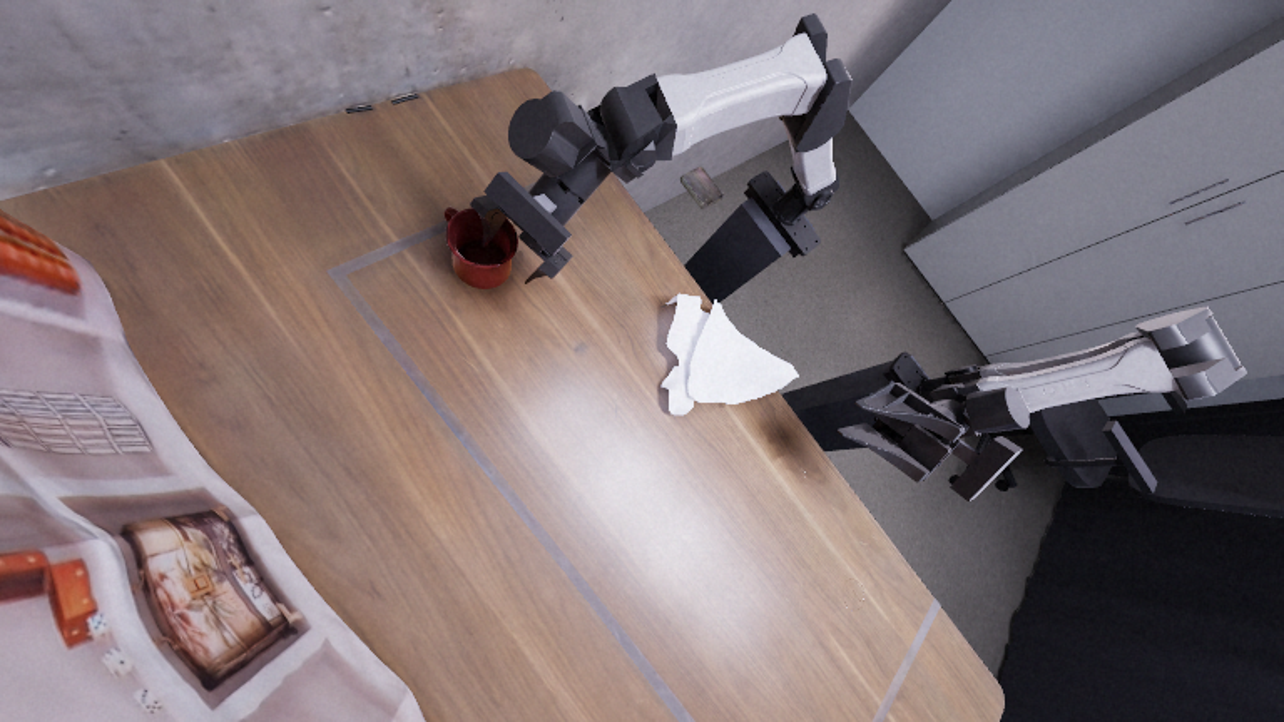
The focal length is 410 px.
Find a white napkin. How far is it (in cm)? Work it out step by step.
Pixel: (744, 363)
Opposite edges: (714, 300), (735, 404)
Span in the image = √((735 − 714)² + (404 − 300)²) = 106 px
Physical span ≈ 18.1 cm
Distance from the camera = focal length × physical span ÷ span in the image = 410 × 18.1 ÷ 106 = 70.0 cm
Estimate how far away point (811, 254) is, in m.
2.18
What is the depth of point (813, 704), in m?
0.62
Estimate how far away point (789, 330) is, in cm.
198.0
